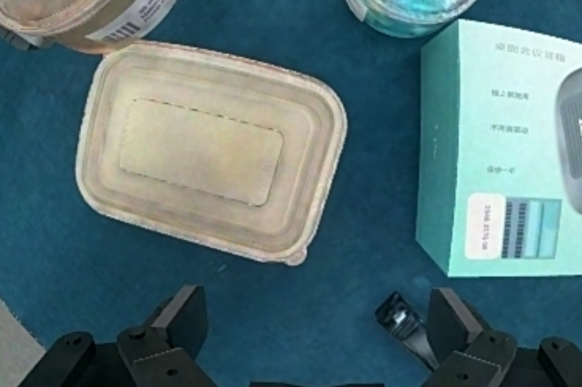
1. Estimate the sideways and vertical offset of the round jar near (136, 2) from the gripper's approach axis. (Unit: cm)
7.7 cm left; 12.6 cm up
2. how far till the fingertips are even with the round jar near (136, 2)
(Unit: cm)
Around 1.8 cm
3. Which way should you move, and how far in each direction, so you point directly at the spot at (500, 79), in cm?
11.1 cm right; 10.5 cm up
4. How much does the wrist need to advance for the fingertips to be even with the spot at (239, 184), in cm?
Around 11.3 cm
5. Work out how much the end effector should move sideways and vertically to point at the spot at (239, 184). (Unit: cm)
5.1 cm left; 3.2 cm up
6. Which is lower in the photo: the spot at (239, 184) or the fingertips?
The fingertips
